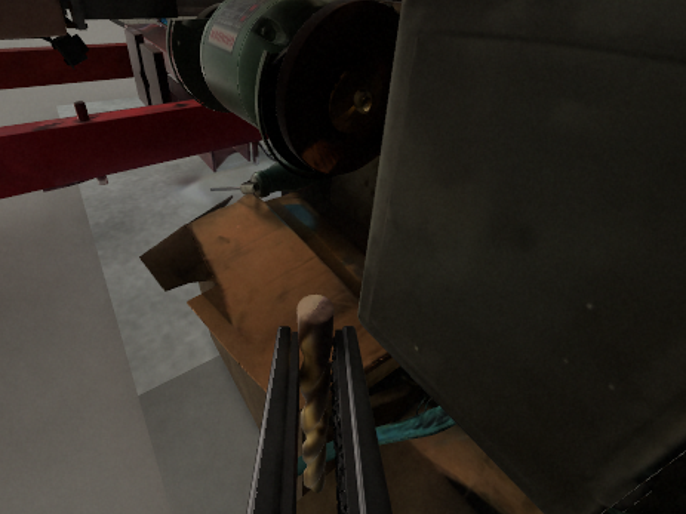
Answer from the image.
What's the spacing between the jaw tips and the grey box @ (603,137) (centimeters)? 10.5 cm.
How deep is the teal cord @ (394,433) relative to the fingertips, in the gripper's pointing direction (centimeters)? 10.7 cm.
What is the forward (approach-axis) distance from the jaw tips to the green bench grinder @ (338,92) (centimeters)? 24.8 cm.
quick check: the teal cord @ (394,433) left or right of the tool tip Right.
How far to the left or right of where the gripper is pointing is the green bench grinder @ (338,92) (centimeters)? 2.3 cm to the right.
